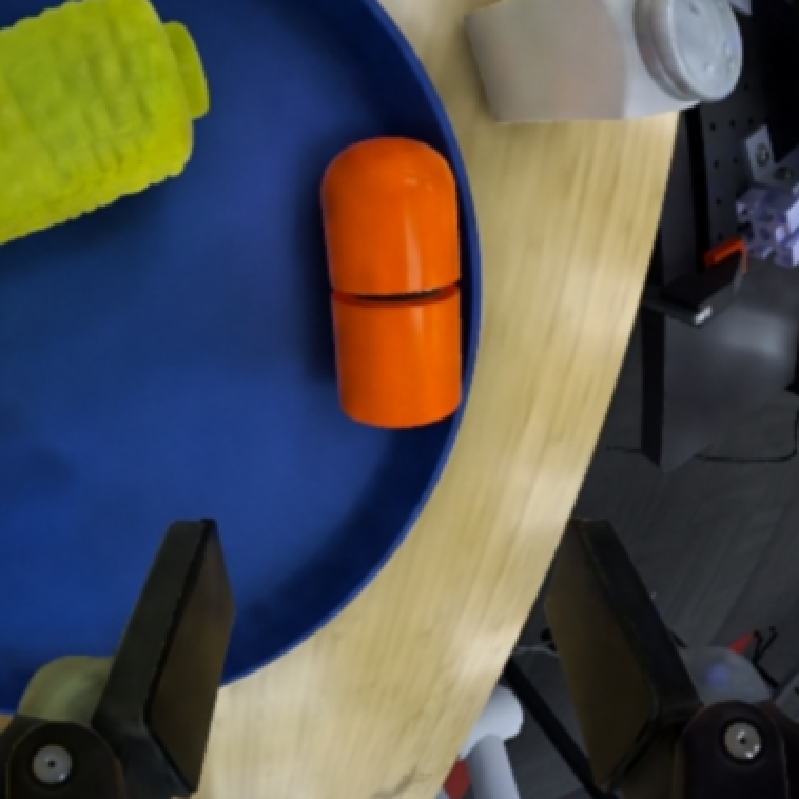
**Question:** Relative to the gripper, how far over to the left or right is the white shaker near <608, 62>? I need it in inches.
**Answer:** right 1.9 inches

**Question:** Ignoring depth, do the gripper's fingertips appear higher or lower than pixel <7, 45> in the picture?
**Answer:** lower

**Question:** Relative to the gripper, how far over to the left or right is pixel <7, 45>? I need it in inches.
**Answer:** left 2.6 inches

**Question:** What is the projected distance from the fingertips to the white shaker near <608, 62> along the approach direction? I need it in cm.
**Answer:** 5.1 centimeters

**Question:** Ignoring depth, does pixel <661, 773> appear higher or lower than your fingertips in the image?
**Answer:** lower

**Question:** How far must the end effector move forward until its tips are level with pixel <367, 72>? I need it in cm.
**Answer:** 7.9 centimeters

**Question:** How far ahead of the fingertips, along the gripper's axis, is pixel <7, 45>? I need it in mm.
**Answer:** 18 millimeters

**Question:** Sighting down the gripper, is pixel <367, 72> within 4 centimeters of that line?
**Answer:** no

